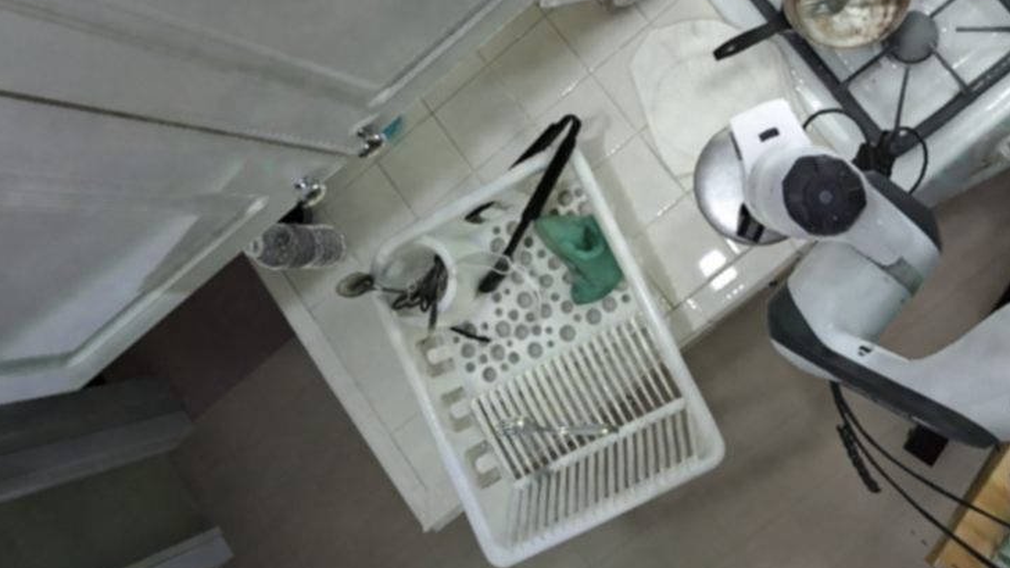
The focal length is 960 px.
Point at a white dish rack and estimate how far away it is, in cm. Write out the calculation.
Pixel: (500, 504)
Edge pixels: (423, 416), (655, 302)
Size in the image = √((655 − 423)² + (416 − 302)²) = 258 px
Physical size ≈ 34.3 cm
Depth = focal length × physical size / size in the image = 960 × 34.3 / 258 = 127.6 cm
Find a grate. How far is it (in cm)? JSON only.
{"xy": [760, 0], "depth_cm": 133.5}
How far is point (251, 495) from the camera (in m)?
2.422
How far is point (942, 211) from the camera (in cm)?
212.9
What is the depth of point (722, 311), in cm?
130.4
